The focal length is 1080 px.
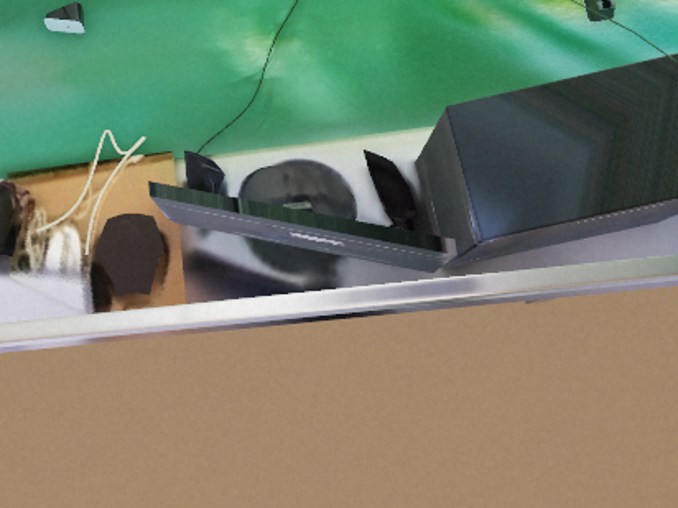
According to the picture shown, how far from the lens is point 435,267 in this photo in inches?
66.97

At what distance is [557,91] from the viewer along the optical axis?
1482mm

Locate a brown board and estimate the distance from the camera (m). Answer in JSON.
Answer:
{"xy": [50, 191], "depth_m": 1.822}

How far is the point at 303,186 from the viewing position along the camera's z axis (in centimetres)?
183.2

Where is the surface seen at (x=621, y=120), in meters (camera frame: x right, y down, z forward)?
(0.360, -0.177, 1.481)

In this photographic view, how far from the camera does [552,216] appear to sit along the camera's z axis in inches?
57.60

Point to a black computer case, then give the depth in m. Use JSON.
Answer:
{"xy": [482, 171], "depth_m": 1.466}

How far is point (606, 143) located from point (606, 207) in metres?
0.084

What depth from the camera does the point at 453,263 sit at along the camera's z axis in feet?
5.773

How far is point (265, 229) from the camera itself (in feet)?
5.374

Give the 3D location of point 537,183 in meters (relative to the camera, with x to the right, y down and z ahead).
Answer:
(0.252, -0.095, 1.467)

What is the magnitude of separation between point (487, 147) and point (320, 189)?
42.9cm

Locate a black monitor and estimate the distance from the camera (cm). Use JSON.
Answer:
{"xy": [325, 219], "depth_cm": 152.1}

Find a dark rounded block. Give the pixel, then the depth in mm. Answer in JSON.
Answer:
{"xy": [119, 254], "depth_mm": 1793}

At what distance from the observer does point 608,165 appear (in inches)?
58.00

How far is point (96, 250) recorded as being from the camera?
1.803 meters
